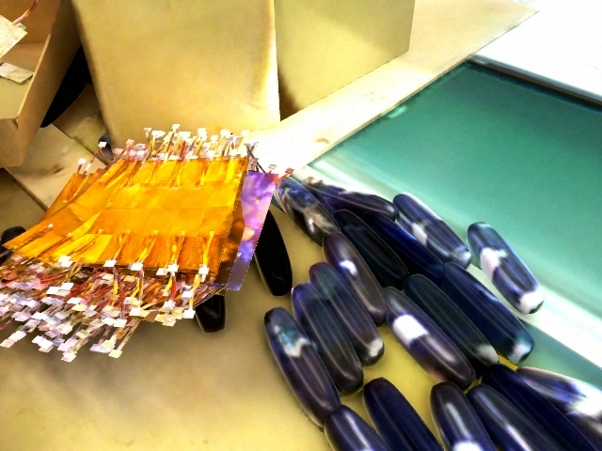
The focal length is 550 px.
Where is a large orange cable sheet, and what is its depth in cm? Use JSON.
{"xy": [216, 189], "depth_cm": 47.3}
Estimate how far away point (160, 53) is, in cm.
55.3
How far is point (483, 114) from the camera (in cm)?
71.2
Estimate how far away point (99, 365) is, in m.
0.438
